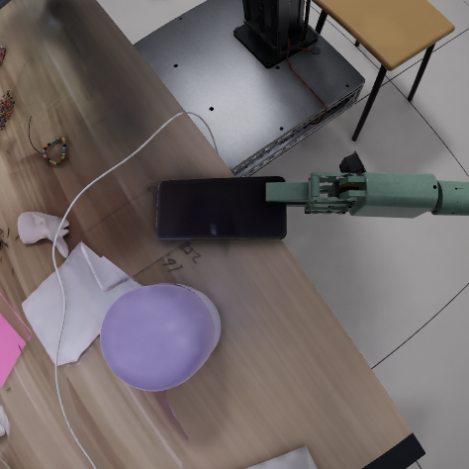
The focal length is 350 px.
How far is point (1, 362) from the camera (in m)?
0.448
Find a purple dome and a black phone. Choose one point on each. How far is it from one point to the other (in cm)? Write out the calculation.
Purple dome: pixel (167, 341), depth ≈ 28.2 cm
Black phone: pixel (175, 211), depth ≈ 44.2 cm
Offset across the image ≈ 11.5 cm
Depth offset = 44.2 − 28.2 = 16.0 cm
Straight-line distance = √(offset across the image² + depth offset²) = √(11.5² + 16.0²) = 19.7 cm
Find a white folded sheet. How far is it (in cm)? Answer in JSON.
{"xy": [87, 306], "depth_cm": 44.5}
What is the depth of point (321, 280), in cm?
112.2
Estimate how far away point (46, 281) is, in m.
0.459
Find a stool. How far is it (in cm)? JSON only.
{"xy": [393, 31], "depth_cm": 76.2}
